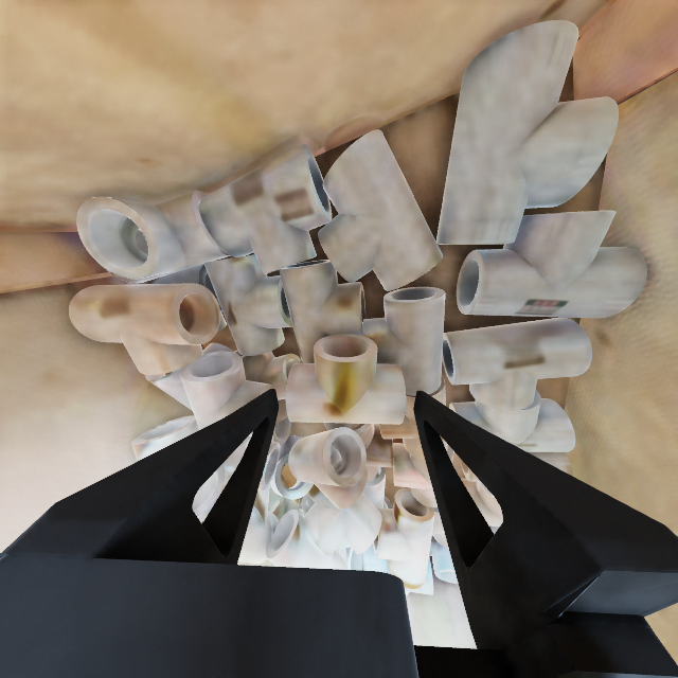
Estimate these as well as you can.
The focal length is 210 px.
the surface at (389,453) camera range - 16.2 centimeters
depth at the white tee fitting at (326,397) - 10.6 centimeters
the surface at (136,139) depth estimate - 6.6 centimeters
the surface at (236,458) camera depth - 14.8 centimeters
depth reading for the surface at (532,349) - 10.8 centimeters
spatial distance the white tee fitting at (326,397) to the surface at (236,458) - 9.6 centimeters
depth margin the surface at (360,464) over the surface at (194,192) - 3.1 centimeters
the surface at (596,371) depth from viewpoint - 12.1 centimeters
